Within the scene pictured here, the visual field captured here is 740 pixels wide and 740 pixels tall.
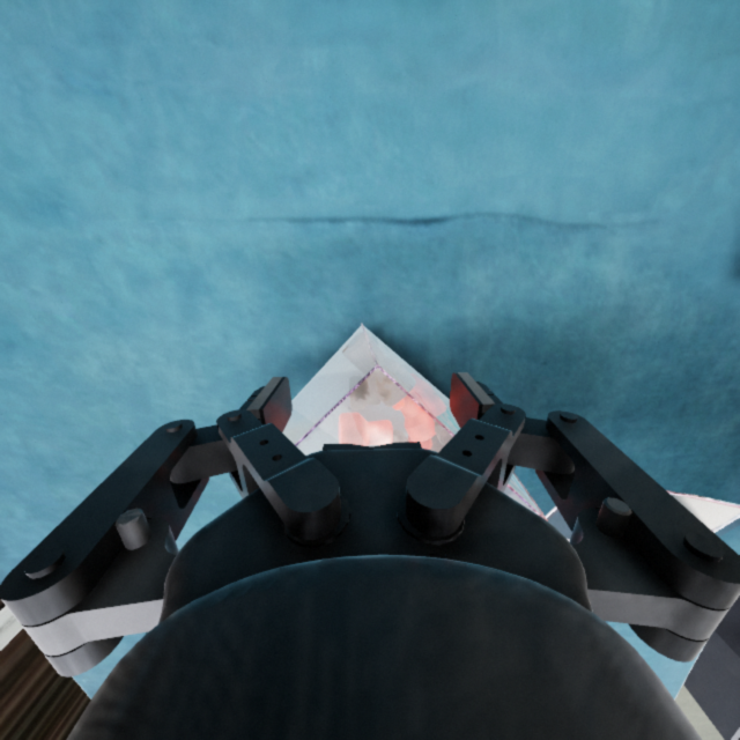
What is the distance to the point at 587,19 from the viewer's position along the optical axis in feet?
0.425

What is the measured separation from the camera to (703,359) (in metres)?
0.187

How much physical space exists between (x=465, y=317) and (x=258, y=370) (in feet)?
0.458

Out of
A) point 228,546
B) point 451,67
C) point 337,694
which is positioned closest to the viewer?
point 337,694

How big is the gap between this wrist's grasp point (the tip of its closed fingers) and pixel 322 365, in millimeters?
48

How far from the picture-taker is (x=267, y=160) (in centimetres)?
14.8

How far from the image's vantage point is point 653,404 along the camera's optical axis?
0.653 feet

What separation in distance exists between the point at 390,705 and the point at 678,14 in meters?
0.256

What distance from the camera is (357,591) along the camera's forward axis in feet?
0.082

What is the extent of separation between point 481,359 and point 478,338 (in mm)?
15

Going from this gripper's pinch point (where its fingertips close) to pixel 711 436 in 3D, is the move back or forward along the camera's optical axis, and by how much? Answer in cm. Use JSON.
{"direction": "forward", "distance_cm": 5.3}

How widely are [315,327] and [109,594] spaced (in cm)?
14.4

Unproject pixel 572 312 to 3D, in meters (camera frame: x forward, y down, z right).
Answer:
(0.177, -0.036, 0.127)

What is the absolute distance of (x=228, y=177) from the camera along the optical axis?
0.496ft

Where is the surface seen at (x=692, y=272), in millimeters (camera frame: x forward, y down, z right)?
(168, -58, 191)

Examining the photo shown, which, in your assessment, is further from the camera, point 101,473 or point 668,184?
point 101,473

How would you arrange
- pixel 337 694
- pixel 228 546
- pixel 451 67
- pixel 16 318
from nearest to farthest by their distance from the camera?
pixel 337 694 < pixel 228 546 < pixel 451 67 < pixel 16 318

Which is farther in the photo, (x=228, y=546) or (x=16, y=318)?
(x=16, y=318)

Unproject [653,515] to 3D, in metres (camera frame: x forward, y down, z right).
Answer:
(0.061, 0.031, 0.061)

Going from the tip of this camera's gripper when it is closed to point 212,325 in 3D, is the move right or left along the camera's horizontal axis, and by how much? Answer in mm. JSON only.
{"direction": "left", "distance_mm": 100}

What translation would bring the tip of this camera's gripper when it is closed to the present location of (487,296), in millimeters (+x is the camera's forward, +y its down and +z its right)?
(18, -54, 72)

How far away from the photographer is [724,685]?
14.99 inches

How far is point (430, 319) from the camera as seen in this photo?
0.584 ft

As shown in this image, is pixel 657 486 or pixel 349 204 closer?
pixel 657 486

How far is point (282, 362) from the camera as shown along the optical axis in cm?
18.8

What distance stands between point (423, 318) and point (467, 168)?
8.2 centimetres

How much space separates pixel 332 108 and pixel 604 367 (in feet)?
0.731
